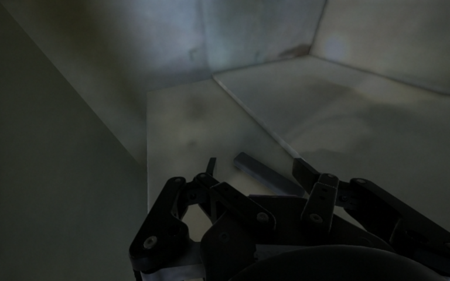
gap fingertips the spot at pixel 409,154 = 221 millimeters.
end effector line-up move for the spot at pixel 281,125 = Right: 63 millimeters and up: 28 millimeters.
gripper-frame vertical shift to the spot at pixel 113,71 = Up: 140 millimeters.
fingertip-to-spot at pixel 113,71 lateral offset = Left: 316 millimeters.
